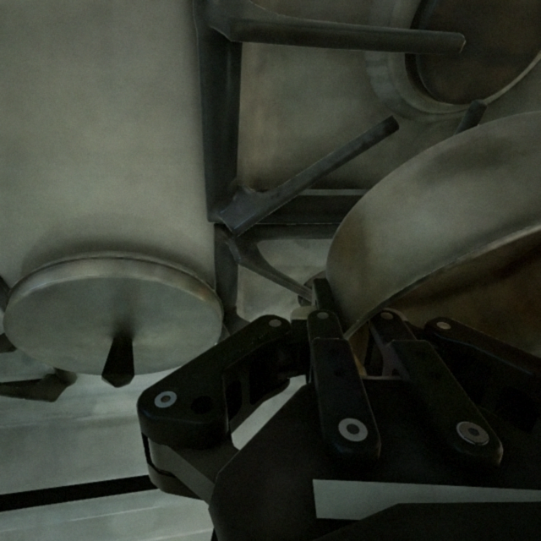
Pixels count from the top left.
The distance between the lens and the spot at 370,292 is 122 millimetres.
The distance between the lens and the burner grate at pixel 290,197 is 187 millimetres.
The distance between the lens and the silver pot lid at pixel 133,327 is 254 millimetres.
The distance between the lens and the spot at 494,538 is 36 millimetres.
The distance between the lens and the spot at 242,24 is 123 millimetres.
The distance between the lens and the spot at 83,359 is 284 millimetres.
